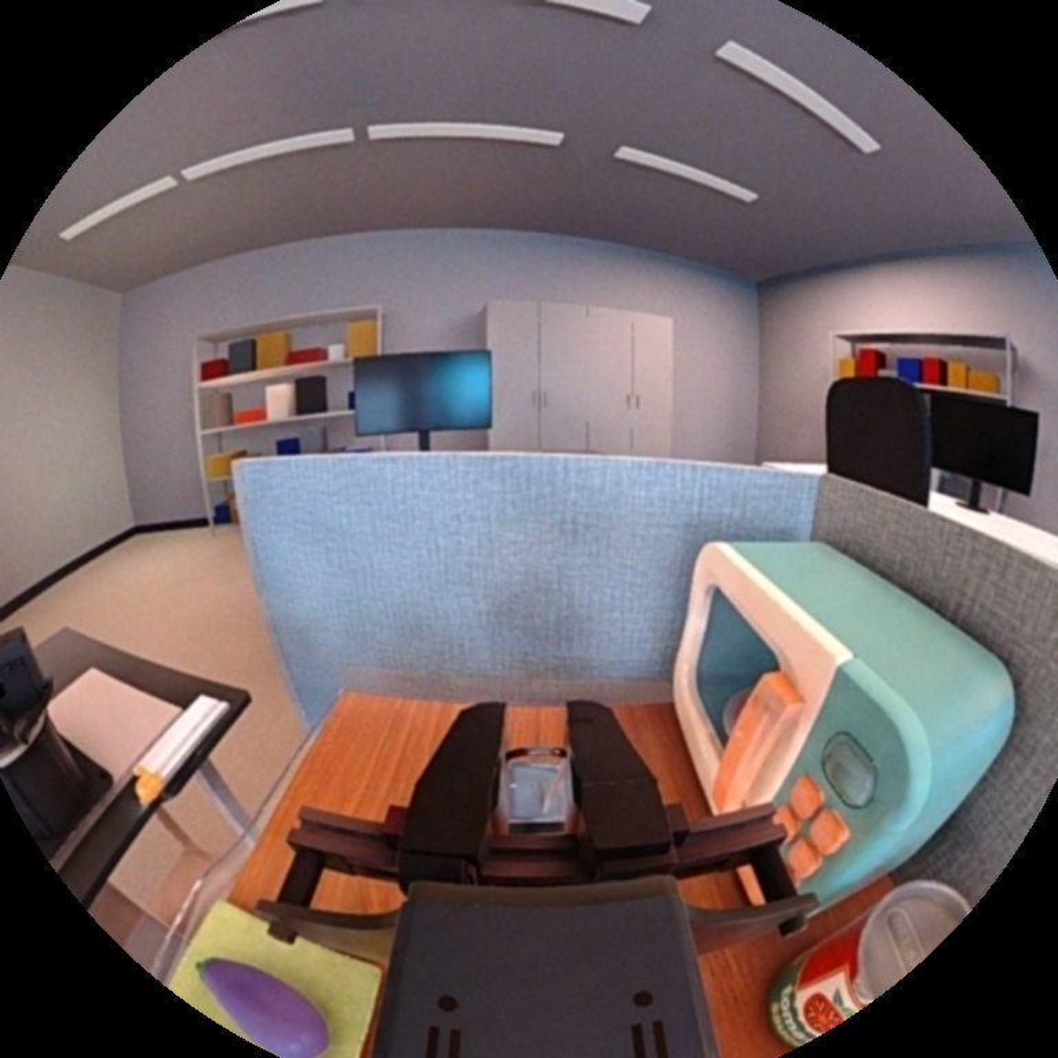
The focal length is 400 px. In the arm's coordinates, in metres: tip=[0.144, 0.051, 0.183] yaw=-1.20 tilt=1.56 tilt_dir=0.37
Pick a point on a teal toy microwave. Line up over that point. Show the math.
Teal toy microwave: at (821, 683)
Going straight down, the gripper lands at: (533, 910)
Gap right in the picture ≈ 0.118 m
Gap up in the picture ≈ 0.022 m
Picture right, in the arm's axes = (cos(yaw), sin(yaw)) = (cos(-1.20), sin(-1.20)) = (0.362, -0.932)
Picture up, in the arm's axes = (-sin(yaw), cos(yaw)) = (0.932, 0.362)
Move = gap right × picture right + gap up × picture up = 0.118 × (0.362, -0.932) + 0.022 × (0.932, 0.362) = (0.063, -0.102) m
Goal = tip + move = (0.144, 0.051) + (0.063, -0.102) = (0.207, -0.051) m
Length of the move = √(0.063² + (-0.102)²) = 0.120 m
Lined up before the move (within 0.02 m)? 0.120 ≥ 0.02, so no
